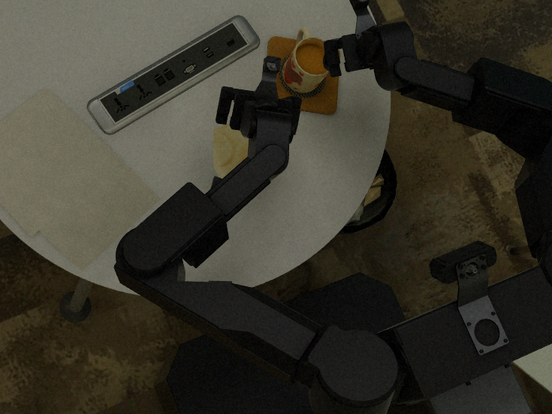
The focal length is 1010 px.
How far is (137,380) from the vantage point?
8.307ft

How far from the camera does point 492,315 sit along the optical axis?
1.501 m

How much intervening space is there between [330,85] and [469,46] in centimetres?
108.9

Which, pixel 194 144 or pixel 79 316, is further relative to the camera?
pixel 79 316

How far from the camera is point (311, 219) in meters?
1.978

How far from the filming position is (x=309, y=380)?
1.468 m

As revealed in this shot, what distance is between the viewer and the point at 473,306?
149.7 centimetres

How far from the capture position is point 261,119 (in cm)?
165.0

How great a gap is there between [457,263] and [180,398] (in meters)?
1.040

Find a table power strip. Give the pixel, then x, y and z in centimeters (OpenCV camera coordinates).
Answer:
[130,107], at (-28.2, -19.2, 193.8)

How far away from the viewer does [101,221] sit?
6.137 feet

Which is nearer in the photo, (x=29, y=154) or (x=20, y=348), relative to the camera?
(x=29, y=154)

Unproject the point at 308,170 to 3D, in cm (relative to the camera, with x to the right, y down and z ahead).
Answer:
(6.4, -7.1, 200.1)

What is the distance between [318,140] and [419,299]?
89.9 centimetres

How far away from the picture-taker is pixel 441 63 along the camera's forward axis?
2977mm

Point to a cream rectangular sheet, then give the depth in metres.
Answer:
[75, 200], 1.867 metres

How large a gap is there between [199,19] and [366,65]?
393 millimetres

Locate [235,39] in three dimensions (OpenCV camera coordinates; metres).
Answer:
(-0.082, -0.338, 2.029)

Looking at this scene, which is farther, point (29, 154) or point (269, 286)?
point (269, 286)
